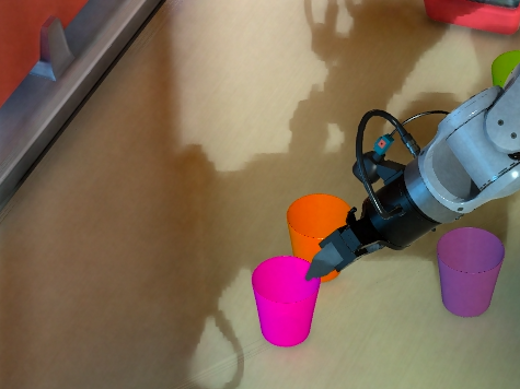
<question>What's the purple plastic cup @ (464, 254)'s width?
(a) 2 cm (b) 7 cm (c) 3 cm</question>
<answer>(b) 7 cm</answer>
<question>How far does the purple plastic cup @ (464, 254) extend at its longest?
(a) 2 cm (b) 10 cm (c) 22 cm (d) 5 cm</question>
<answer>(b) 10 cm</answer>
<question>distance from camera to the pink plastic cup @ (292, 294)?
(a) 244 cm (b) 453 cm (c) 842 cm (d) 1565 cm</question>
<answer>(a) 244 cm</answer>
